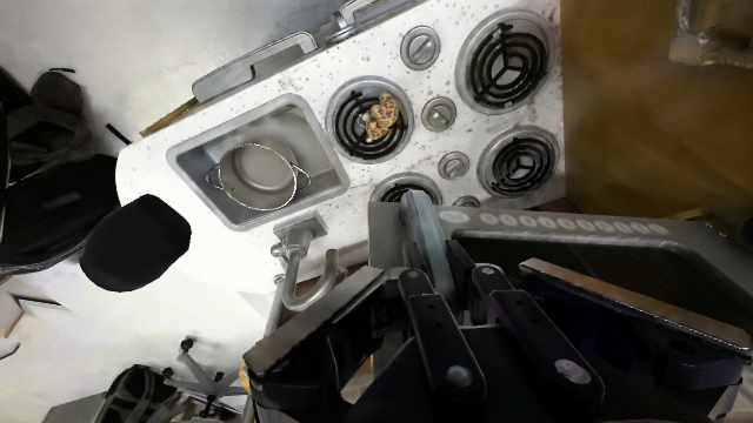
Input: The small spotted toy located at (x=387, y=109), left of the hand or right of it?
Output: left
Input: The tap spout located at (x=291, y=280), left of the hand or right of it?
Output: left
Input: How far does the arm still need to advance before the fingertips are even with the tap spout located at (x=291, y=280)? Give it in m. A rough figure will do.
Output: 0.26 meters
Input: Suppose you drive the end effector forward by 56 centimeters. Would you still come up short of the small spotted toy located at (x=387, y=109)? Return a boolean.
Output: false
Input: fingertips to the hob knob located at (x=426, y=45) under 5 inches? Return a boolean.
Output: false
